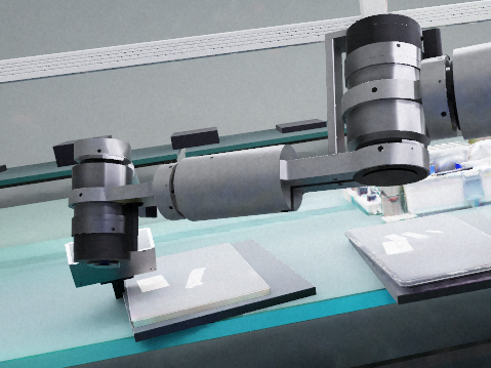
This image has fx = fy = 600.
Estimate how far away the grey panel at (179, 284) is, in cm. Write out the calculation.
True size ~ 23.1 cm
Endpoints: (128, 297), (251, 267)
Apparent size = sqrt((251 - 128)**2 + (297 - 267)**2) = 127 px
Depth = focal length * true size / apparent size = 600 * 23.1 / 127 = 109.1 cm
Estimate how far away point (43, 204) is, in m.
2.506
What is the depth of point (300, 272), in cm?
118.8
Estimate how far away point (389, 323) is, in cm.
272.1
